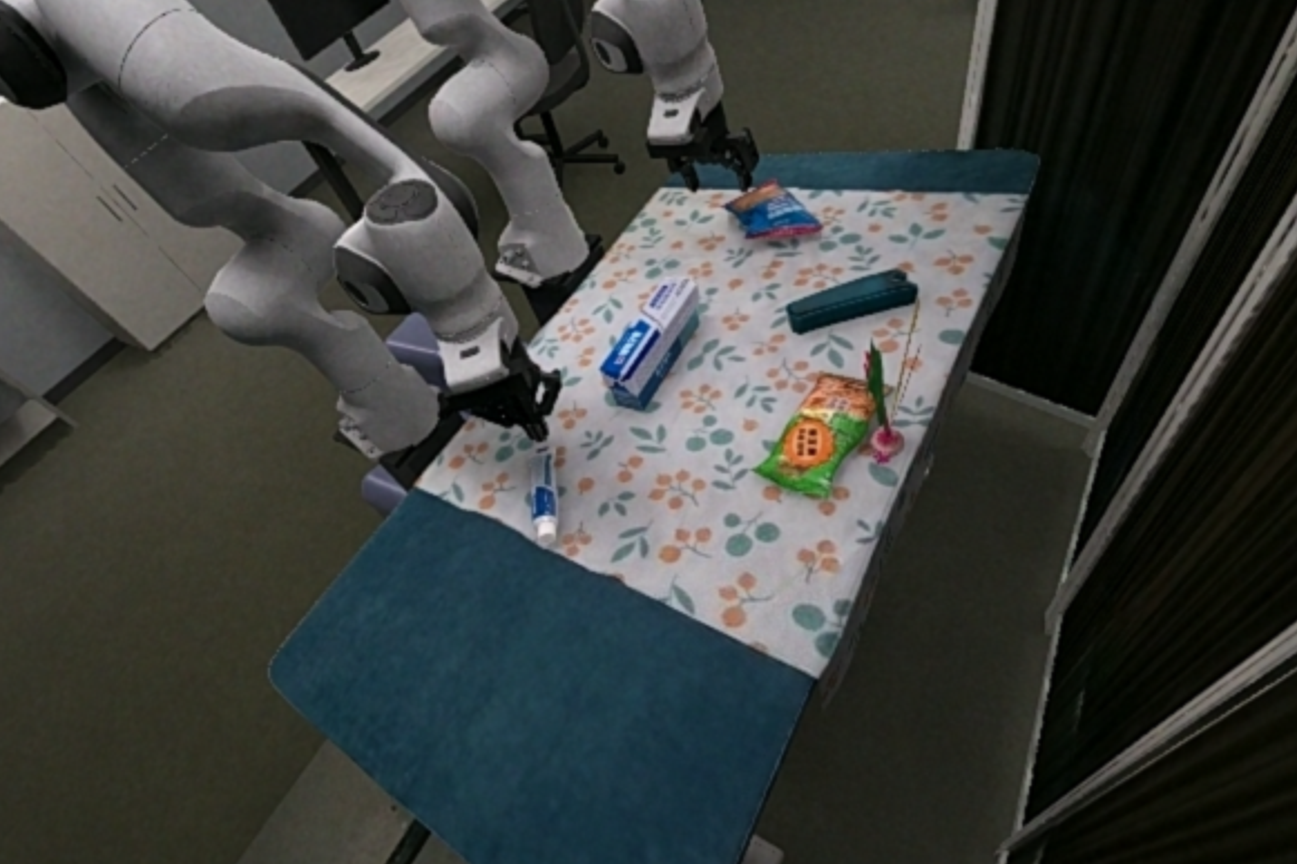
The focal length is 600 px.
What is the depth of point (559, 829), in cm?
63.3
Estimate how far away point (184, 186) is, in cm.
74.2
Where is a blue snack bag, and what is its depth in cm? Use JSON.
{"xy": [766, 213], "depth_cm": 110.9}
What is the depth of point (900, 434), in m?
0.774
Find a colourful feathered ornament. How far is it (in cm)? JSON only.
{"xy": [880, 443], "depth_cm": 77.6}
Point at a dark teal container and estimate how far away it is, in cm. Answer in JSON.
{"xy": [824, 302], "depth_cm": 92.6}
